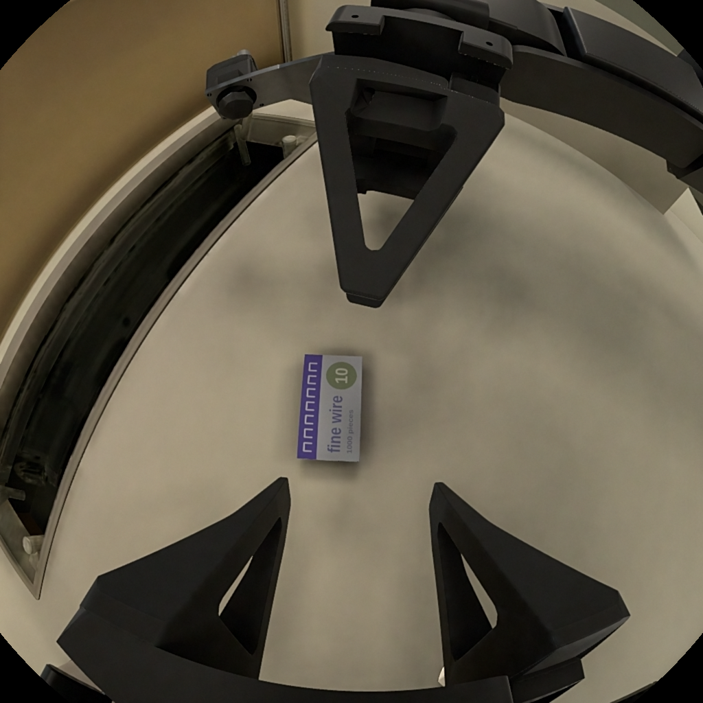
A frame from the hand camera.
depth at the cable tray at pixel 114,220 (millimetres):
166
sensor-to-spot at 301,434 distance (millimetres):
137
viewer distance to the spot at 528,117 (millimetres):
281
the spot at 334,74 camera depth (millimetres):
73
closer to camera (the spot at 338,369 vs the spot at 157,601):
spot at 157,601
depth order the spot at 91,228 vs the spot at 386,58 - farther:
spot at 91,228
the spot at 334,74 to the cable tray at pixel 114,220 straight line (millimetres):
193
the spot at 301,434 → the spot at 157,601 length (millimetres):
105
